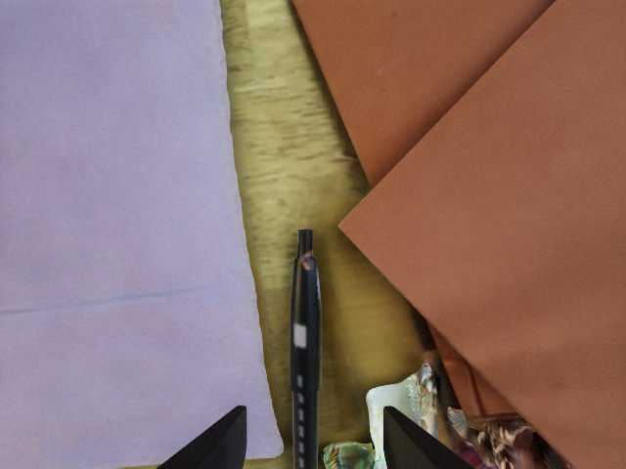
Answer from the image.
Q: Which one is deeper in the image, the spot at x=412, y=414 or the spot at x=506, y=275? Tell me briefly.
A: The spot at x=412, y=414.
Q: Which one is deeper in the image, the spot at x=550, y=339 or the spot at x=138, y=405? Tell me briefly.
A: The spot at x=138, y=405.
Q: The black pen at x=300, y=349 — depth? Roughly is fine. Tell me briefly.
A: About 9 centimetres from the camera.
Q: What depth would a depth sensor at the camera report for the spot at x=129, y=140? Roughly is fine. Tell me briefly.
A: The depth is 9 centimetres.
